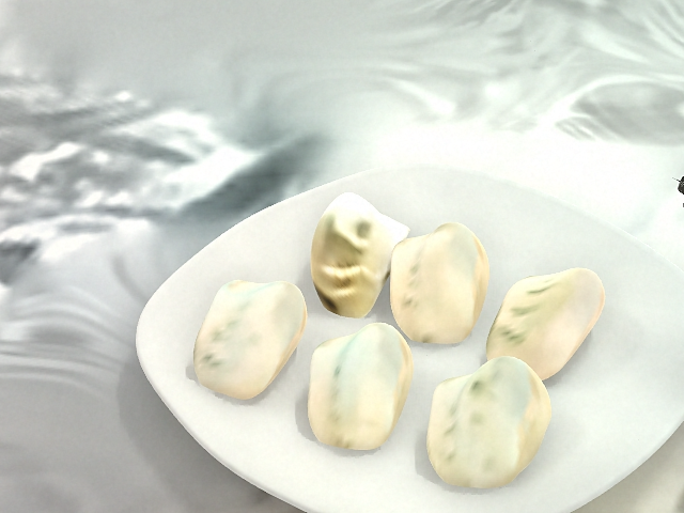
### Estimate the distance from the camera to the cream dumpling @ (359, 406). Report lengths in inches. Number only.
18.2

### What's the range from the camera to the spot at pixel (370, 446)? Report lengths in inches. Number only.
18.4

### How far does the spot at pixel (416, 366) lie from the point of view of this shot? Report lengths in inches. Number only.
19.8

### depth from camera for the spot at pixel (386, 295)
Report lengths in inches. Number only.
21.0

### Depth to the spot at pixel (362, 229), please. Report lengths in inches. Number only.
20.7

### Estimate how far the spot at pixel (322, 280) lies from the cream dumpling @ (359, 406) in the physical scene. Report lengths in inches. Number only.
2.9

